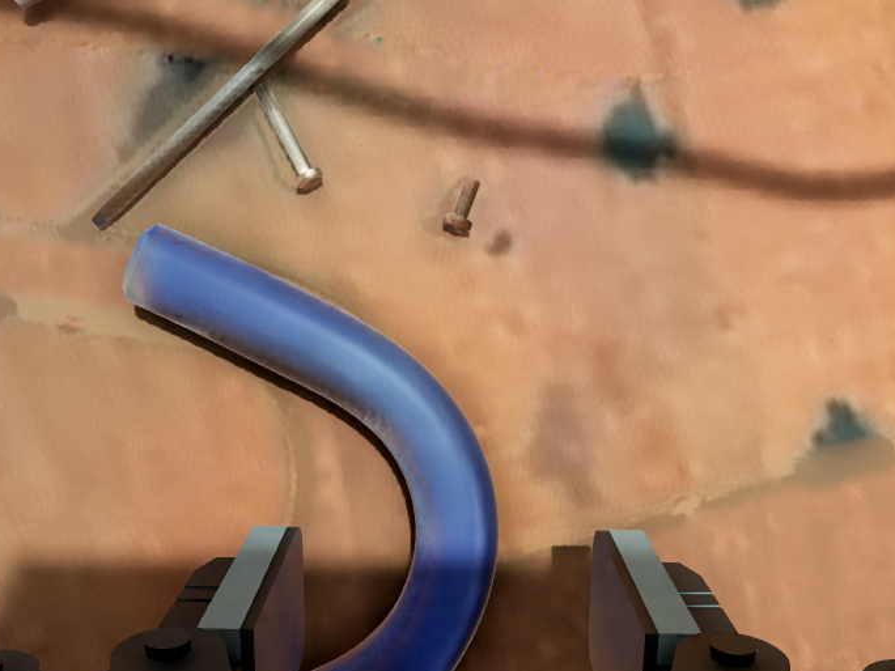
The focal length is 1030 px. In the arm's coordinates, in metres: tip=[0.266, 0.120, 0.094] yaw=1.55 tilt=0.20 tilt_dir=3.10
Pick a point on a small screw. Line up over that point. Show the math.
Small screw: at (267, 98)
Going straight down, the gripper lands at: (446, 579)
Error right in the picture ≈ -0.032 m
Error up in the picture ≈ 0.079 m
Picture right, in the arm's axes = (cos(yaw), sin(yaw)) = (cos(1.55), sin(1.55)) = (0.021, 1.000)
Picture up, in the arm's axes = (-sin(yaw), cos(yaw)) = (-1.000, 0.021)
Move = error right × picture right + error up × picture up = -0.032 × (0.021, 1.000) + 0.079 × (-1.000, 0.021) = (-0.080, -0.030) m
Target = tip + move = (0.266, 0.120) + (-0.080, -0.030) = (0.186, 0.090) m
Length of the move = √((-0.080)² + (-0.030)²) = 0.085 m
Lined up already (within 0.02 m)? 0.085 ≥ 0.02, so no
